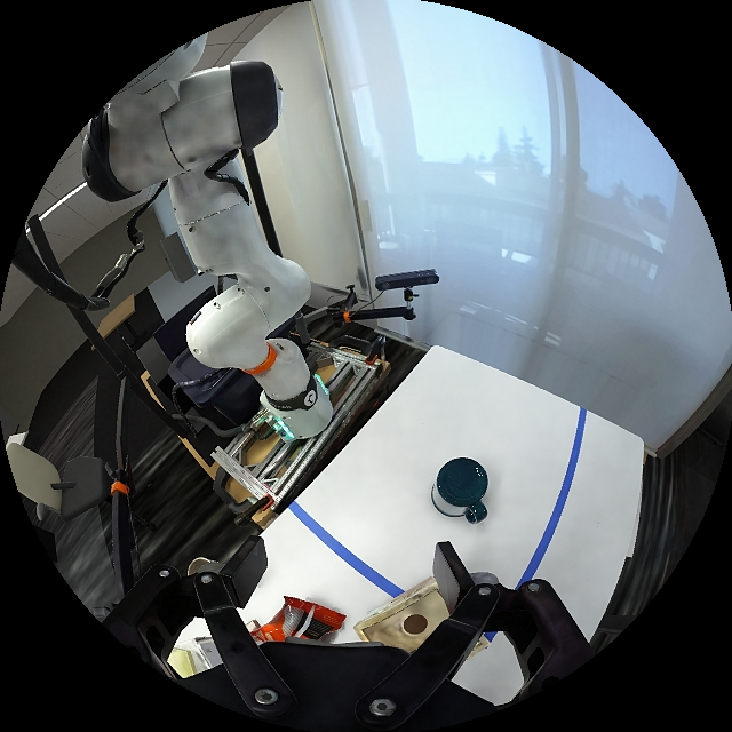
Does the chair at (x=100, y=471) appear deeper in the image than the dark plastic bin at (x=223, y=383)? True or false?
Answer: true
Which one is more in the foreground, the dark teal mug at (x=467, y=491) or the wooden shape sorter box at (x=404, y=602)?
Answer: the wooden shape sorter box
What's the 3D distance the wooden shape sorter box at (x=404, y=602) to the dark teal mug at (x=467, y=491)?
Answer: 21.9 cm
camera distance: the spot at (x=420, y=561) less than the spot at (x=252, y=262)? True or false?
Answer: false
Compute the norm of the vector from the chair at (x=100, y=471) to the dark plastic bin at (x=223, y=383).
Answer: 132.9 cm
